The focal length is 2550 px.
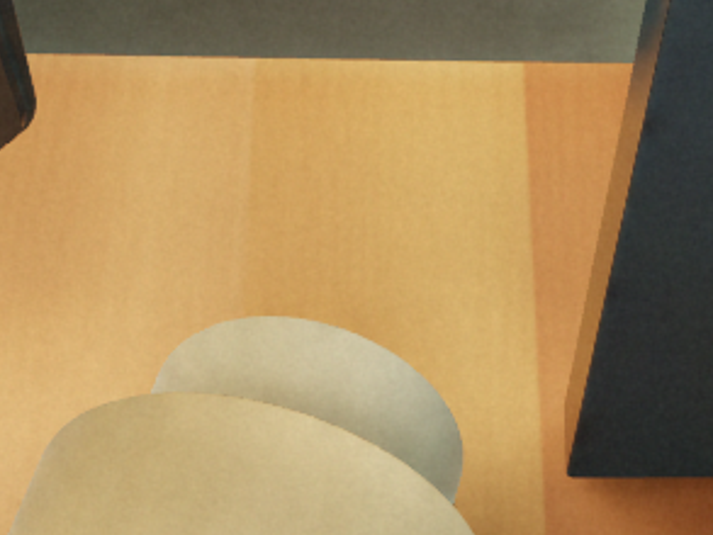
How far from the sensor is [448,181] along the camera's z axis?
27.3 cm

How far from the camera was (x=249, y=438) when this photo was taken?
0.201 m

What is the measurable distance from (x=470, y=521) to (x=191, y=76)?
0.066 metres

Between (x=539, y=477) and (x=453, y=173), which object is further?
(x=453, y=173)

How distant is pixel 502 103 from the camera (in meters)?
0.280

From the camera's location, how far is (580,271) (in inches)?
10.43

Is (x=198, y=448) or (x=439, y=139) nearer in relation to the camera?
(x=198, y=448)

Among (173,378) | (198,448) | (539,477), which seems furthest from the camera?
(539,477)

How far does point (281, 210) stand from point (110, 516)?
0.078 meters

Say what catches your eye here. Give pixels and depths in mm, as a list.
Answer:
- hollow ring (315, 511): 198 mm

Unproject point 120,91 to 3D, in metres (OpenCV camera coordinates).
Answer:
(-0.026, -0.019, 0.281)

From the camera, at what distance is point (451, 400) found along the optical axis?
254 mm

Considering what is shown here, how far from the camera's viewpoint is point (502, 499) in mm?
246

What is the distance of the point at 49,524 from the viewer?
0.661ft

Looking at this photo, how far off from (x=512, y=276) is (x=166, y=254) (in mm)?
36

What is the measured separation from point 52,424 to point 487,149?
0.189 feet

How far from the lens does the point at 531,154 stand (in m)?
0.276

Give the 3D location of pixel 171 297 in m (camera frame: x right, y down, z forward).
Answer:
(-0.019, 0.003, 0.263)
